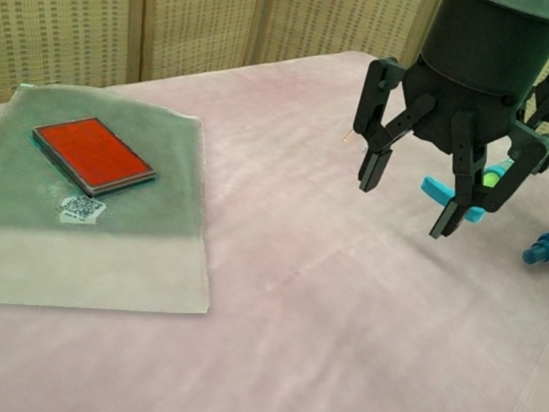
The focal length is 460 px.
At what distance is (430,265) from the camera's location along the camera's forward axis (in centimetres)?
54.2

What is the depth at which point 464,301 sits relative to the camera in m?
0.51

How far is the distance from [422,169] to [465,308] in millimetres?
289

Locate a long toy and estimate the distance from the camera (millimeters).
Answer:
[433, 185], 525 millimeters

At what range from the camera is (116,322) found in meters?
0.38

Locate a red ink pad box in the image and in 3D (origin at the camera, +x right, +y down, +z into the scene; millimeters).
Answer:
(123, 187), at (-161, -20, 491)

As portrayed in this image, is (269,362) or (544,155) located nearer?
(544,155)

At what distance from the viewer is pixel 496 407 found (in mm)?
405

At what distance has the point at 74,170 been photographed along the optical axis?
1.576ft

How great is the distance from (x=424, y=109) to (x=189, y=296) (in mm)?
251

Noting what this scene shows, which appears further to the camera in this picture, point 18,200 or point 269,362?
point 18,200

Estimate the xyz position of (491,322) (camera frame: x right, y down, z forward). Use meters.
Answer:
(0.232, 0.124, 0.490)

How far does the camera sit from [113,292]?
0.40 m

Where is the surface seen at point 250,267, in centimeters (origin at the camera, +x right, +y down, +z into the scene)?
(-2.4, 6.3, 46.8)

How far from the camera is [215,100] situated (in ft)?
2.44

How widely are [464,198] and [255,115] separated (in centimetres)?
46.3

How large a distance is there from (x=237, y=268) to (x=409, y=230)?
0.811ft

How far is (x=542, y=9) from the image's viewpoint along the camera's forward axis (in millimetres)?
244

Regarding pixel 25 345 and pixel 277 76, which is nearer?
pixel 25 345
